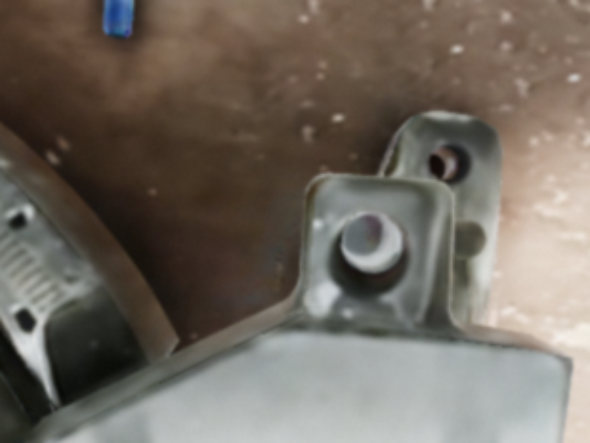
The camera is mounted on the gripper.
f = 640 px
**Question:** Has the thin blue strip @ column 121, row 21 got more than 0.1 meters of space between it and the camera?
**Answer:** yes

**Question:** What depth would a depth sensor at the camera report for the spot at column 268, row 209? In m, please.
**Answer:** 0.202

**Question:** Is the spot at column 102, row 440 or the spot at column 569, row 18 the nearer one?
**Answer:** spot at column 102, row 440

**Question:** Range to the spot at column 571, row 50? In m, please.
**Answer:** 0.201

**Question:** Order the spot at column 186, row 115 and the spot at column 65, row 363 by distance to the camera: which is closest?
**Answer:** spot at column 65, row 363

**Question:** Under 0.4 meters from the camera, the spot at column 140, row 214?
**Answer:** yes

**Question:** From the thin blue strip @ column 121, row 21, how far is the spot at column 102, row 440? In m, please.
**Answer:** 0.126

